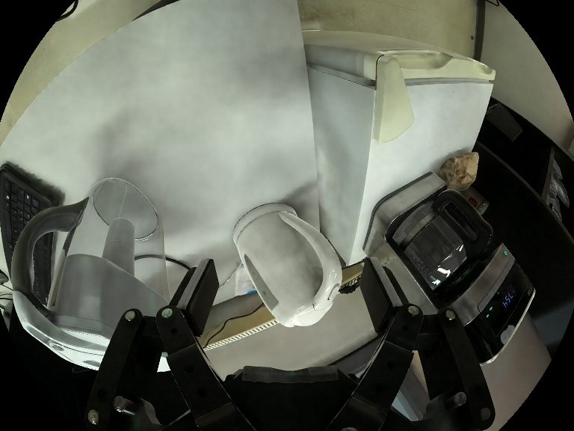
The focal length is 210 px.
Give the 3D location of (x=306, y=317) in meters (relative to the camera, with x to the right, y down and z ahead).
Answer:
(0.034, 0.173, 0.322)

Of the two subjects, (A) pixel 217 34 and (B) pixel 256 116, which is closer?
(A) pixel 217 34

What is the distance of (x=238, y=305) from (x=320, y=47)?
2.523ft

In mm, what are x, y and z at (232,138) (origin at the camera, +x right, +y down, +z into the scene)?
(-85, -121, 305)

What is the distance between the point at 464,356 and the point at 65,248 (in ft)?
1.071

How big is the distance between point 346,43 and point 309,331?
2.407 feet

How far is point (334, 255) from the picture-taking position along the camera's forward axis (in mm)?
312

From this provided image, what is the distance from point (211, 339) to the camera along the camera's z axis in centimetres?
56.4

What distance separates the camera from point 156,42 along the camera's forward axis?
15.6 centimetres

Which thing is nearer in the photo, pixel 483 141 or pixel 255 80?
pixel 255 80

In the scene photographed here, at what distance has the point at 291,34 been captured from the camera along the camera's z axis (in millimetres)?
217

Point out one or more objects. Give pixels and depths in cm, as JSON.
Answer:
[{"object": "glass coffee pot", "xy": [445, 255], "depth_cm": 28.6}, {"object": "water filter pitcher", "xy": [121, 243], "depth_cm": 18.5}, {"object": "white electric kettle", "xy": [281, 267], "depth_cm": 34.6}, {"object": "mini fridge door", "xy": [347, 63], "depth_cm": 21.1}]

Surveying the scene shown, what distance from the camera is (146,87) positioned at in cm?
19.2

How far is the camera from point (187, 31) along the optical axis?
0.164m

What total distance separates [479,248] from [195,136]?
50.1 centimetres

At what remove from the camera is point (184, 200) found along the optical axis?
13.43 inches

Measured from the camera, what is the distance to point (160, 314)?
0.068 metres

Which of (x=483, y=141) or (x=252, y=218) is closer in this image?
(x=252, y=218)
